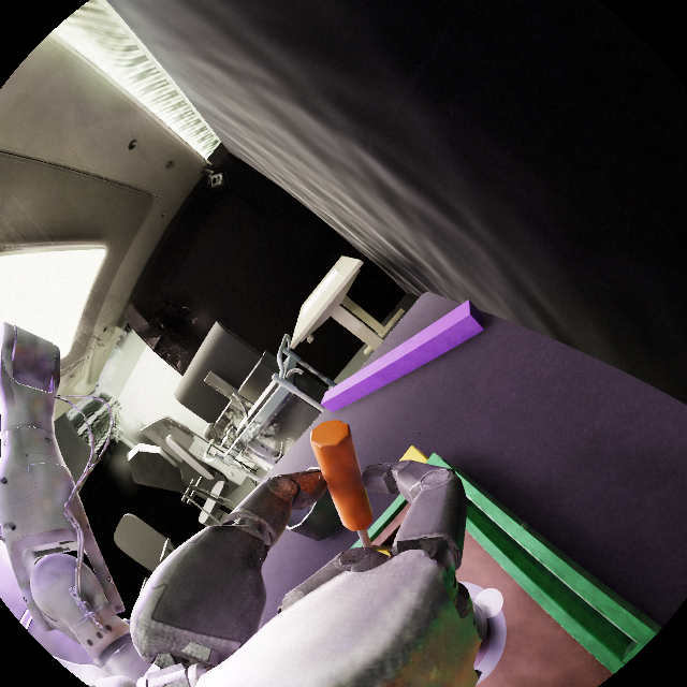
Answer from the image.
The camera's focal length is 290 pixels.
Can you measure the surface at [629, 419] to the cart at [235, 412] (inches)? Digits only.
64.4

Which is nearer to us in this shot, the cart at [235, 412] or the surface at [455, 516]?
surface at [455, 516]

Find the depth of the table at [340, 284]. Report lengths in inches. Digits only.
59.7

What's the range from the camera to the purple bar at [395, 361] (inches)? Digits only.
16.8

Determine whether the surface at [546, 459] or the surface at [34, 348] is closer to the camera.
surface at [546, 459]

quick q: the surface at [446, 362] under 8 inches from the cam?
No

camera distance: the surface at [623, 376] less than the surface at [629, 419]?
No

